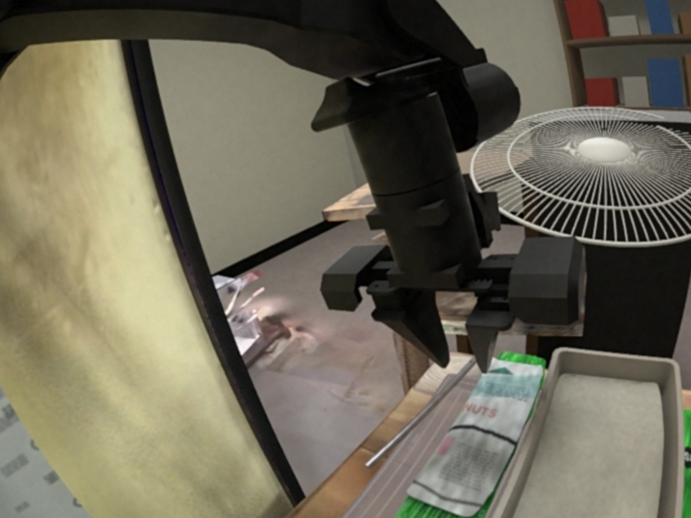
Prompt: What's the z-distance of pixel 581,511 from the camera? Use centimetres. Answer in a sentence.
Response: That's 16.4 cm.

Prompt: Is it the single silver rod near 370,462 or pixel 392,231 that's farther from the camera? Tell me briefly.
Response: the single silver rod near 370,462

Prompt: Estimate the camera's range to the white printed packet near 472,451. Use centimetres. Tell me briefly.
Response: About 27.5 cm.

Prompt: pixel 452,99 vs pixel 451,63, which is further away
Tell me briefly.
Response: Probably pixel 452,99.

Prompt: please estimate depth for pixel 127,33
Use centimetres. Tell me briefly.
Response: About 12.9 cm.

